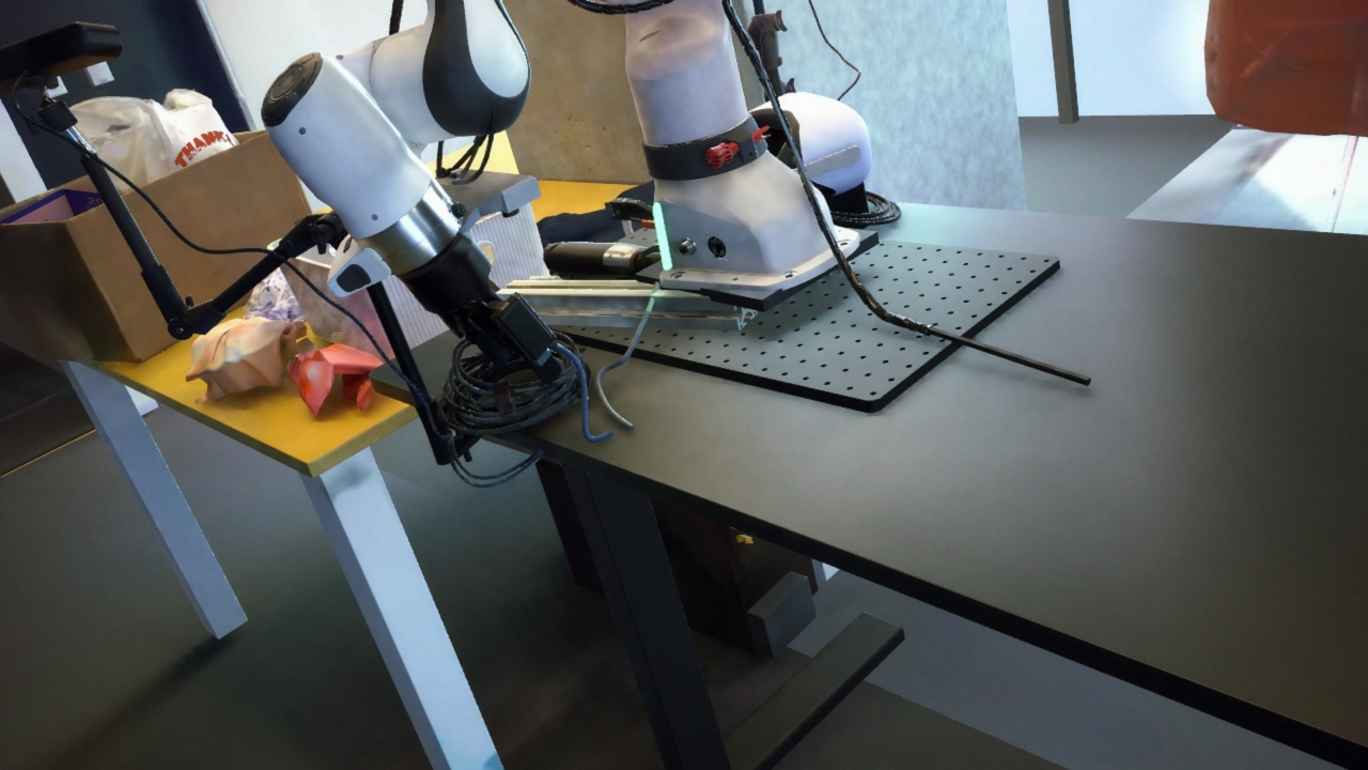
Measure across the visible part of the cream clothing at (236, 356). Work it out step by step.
Actual size ≈ 18.5 cm
Edges: (190, 366), (310, 341)
Size in pixels = √((310 - 190)² + (366 - 341)²) = 123 px
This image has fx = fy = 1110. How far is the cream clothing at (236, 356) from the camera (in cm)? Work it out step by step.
Distance = focal length · actual size / size in pixels = 1110 · 18.5 / 123 = 167.0 cm
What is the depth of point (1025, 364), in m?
0.917
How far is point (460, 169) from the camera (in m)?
1.047
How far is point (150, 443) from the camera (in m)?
2.361
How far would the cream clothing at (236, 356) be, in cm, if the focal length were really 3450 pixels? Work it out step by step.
Distance = focal length · actual size / size in pixels = 3450 · 18.5 / 123 = 518.9 cm
